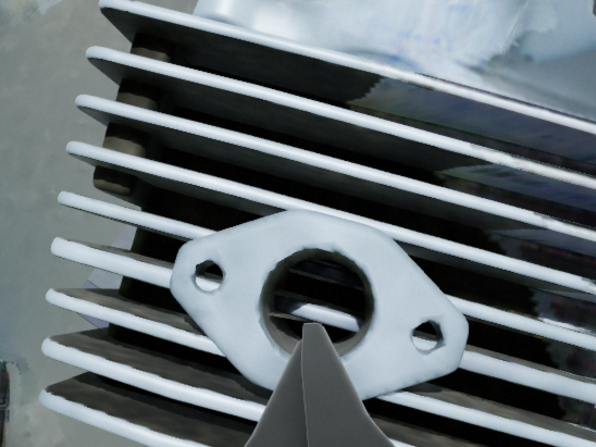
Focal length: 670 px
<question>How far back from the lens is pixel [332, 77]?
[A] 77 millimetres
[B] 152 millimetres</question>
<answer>B</answer>
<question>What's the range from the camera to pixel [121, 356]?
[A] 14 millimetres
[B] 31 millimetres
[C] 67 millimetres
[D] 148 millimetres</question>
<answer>D</answer>
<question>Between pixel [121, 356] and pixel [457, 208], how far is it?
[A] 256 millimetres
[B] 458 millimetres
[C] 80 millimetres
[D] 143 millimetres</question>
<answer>C</answer>
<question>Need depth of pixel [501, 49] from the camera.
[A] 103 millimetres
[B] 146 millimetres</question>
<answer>B</answer>
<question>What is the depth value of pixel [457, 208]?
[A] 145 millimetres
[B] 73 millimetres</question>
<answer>A</answer>
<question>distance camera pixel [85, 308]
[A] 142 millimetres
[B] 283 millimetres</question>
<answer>A</answer>
